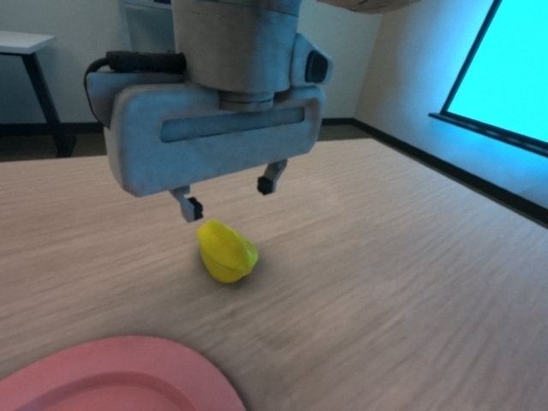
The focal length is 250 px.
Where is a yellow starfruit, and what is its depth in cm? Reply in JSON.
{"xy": [229, 253], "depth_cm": 29.5}
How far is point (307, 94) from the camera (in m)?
0.23
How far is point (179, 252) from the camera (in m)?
0.35
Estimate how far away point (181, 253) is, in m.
0.34
